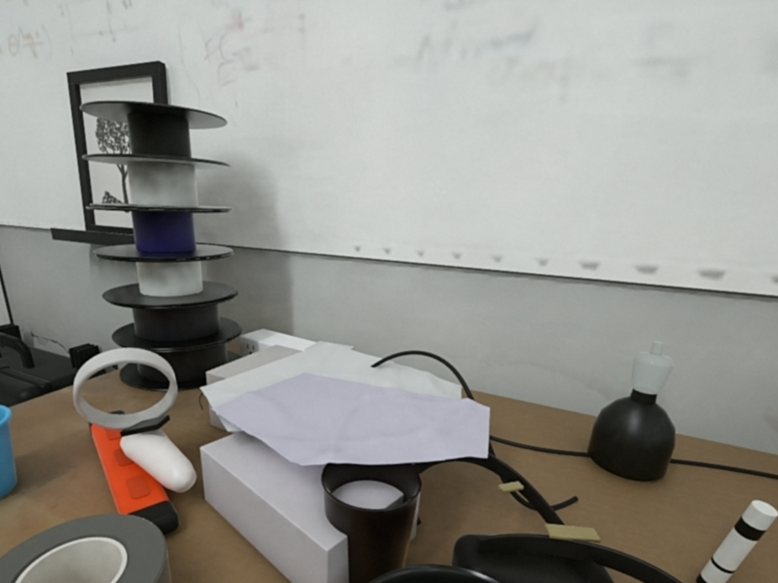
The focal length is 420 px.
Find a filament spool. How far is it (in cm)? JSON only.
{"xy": [161, 284], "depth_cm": 64.0}
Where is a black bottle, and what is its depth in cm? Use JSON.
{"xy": [643, 435], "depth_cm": 45.2}
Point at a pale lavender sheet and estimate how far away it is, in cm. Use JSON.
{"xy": [294, 427], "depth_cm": 37.8}
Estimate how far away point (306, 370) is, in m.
0.539
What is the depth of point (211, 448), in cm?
39.5
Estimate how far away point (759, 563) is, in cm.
36.4
